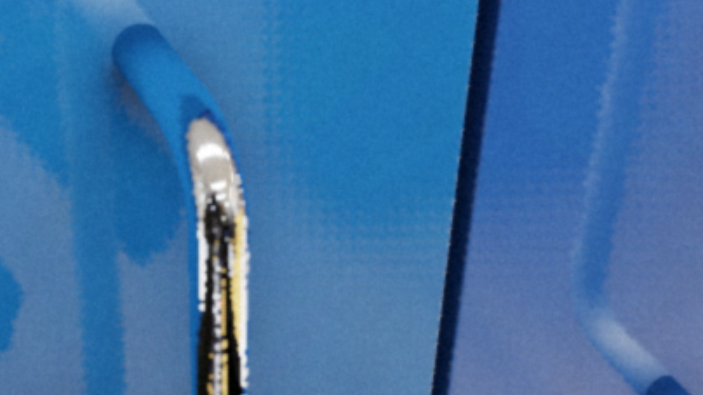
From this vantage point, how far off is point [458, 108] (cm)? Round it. 20 cm, roughly.
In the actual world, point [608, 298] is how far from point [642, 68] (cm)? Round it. That's roughly 5 cm.
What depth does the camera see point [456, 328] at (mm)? That's 225 mm.
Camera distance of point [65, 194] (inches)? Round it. Looks like 7 in.
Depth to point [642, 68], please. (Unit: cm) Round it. Looks like 21 cm.
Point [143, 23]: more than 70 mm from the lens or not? Yes.
